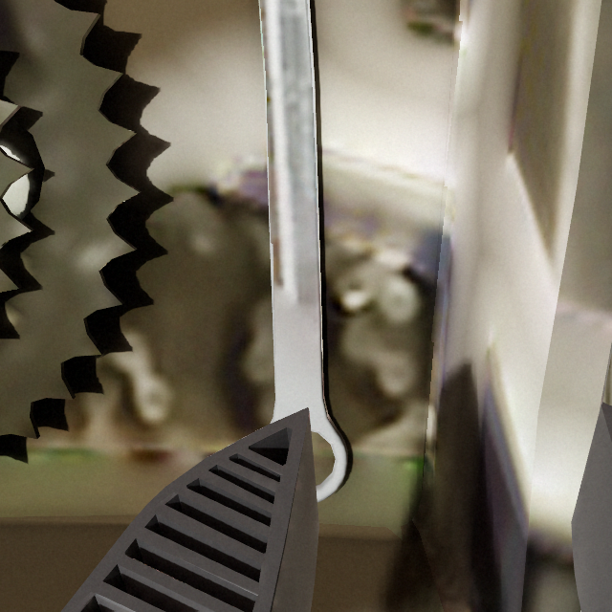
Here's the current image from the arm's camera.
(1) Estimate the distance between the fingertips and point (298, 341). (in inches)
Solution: about 4.1in
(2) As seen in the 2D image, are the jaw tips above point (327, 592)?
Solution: yes
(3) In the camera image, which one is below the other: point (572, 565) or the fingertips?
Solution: point (572, 565)
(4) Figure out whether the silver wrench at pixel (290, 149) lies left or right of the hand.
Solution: left
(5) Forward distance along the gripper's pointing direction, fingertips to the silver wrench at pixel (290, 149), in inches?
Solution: about 4.2in
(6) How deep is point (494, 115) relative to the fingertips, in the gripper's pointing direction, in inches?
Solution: about 3.8in
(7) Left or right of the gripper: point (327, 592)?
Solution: left
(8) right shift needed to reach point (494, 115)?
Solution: yes
